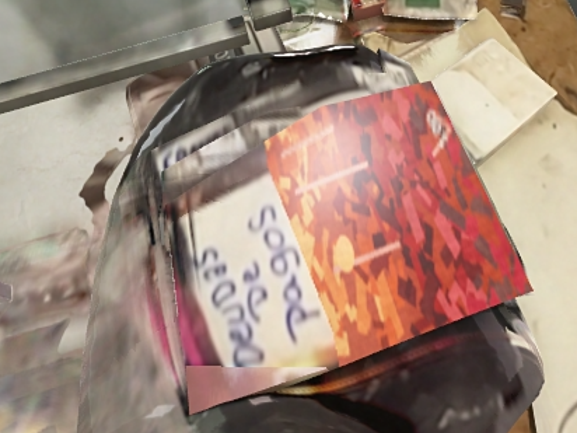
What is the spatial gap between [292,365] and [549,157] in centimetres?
30.3

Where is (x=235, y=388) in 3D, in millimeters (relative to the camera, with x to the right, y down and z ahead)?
(-34, 111, 367)

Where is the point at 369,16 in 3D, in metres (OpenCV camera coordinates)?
(0.084, -0.209, 0.561)

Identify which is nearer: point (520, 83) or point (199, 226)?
point (199, 226)

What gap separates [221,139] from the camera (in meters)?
0.40

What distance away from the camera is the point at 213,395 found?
14.36 inches

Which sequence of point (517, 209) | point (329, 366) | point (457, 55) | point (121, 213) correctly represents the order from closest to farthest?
1. point (329, 366)
2. point (121, 213)
3. point (517, 209)
4. point (457, 55)

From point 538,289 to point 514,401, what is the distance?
0.12 m

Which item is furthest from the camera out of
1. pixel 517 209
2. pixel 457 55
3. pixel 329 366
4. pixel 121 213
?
pixel 457 55

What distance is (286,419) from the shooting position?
0.35m

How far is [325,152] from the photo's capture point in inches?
15.12

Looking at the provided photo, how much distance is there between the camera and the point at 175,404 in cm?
37.0

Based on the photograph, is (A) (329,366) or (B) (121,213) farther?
(B) (121,213)

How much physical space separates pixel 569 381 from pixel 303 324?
22.4 cm

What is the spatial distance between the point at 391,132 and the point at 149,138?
0.598 feet

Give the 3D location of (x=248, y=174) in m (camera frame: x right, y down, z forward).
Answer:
(-0.028, -0.030, 0.384)

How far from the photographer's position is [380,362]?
383mm

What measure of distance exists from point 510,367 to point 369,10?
0.36m

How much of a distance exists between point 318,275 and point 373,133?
10.6 centimetres

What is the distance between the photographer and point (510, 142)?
0.50 m

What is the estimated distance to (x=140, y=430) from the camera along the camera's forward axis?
0.37 m

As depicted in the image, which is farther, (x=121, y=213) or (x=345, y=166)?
(x=121, y=213)

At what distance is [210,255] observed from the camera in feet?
1.24
